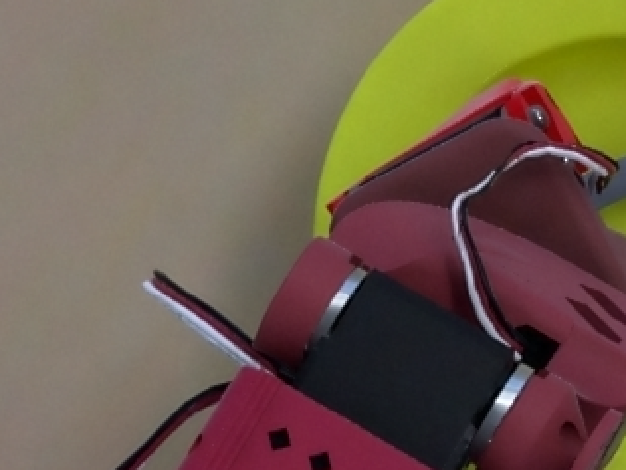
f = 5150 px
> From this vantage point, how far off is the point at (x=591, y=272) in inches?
Approximately 38.2 in.
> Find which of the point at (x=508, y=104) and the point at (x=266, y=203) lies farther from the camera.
It's the point at (x=266, y=203).
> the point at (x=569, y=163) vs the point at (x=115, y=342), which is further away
It's the point at (x=115, y=342).
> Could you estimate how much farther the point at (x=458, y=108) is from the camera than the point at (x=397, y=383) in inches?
Approximately 6.8 in.
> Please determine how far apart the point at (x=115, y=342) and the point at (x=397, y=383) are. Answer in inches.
9.5 in
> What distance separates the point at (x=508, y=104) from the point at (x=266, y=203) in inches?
Around 6.3 in, point to point.
